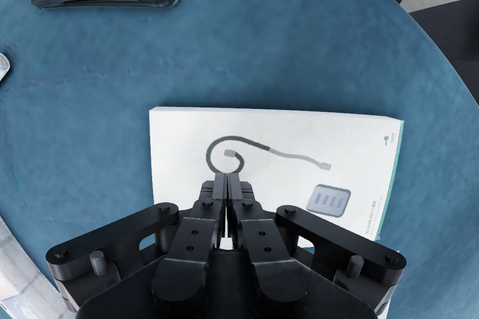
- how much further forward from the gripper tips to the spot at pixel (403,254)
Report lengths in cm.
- 5.4 cm
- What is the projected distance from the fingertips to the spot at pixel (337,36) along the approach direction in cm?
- 5.6 cm
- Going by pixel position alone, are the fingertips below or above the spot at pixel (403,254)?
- above
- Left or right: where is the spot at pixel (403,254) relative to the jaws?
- right
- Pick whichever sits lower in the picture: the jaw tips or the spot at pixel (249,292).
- the spot at pixel (249,292)
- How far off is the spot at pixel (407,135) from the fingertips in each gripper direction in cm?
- right by 16.2 cm, up by 2.2 cm, forward by 5.6 cm
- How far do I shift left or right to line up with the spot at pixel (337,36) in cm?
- right by 8.5 cm
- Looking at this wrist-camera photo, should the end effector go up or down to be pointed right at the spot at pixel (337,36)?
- up
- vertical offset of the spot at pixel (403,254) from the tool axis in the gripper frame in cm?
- down by 11.3 cm
